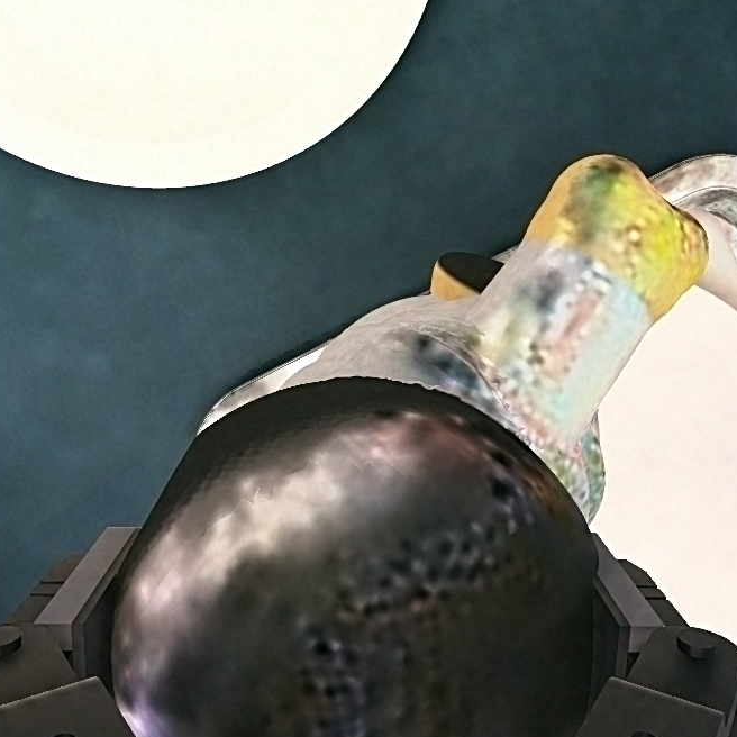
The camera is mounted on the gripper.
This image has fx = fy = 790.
Prompt: is pixel (137, 353) closer than 20 cm to the camera
Yes or no?
Response: No

Prompt: Can you measure pixel (37, 348) to pixel (390, 344)?
Response: 21.3 cm

Prompt: Which is the closer of the two, pixel (390, 344) or pixel (158, 292)?
Response: Pixel (390, 344)

Prompt: What depth does the camera see pixel (347, 735) at?
Response: 10.6 cm

Prompt: Does pixel (184, 502) appear closer to the camera than pixel (37, 348) in this picture? Yes or no?
Response: Yes

Prompt: Find the depth of pixel (733, 402).
Response: 30.4 cm

